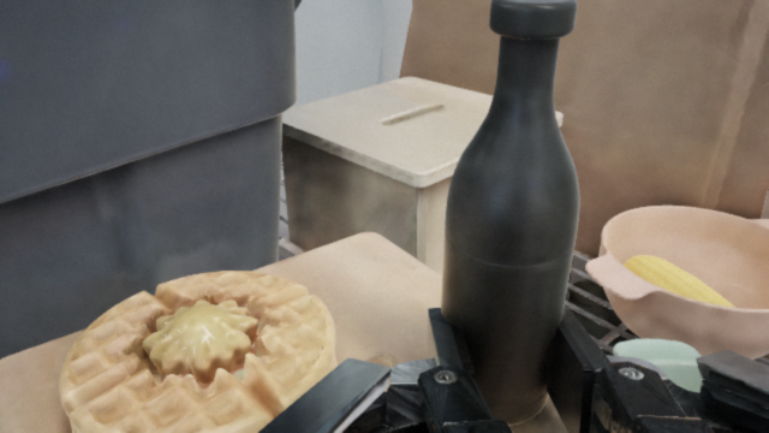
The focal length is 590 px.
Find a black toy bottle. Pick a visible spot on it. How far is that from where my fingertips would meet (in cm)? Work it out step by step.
Where the fingertips would meet: pixel (495, 338), depth ≈ 16.9 cm
Black toy bottle: pixel (499, 290), depth ≈ 14.0 cm
Ahead = object depth - fingertip depth = 14.0 - 16.9 = -2.9 cm
Right of the fingertips ≈ -0.5 cm
Down from the fingertips ≈ -1.7 cm
Straight-line distance = sqrt(ahead^2 + right^2 + down^2) = sqrt((-2.9)^2 + (-0.5)^2 + (-1.7)^2) = 3.4 cm
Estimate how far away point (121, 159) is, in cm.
23.3
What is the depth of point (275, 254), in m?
0.34
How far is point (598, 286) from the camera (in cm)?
101.4
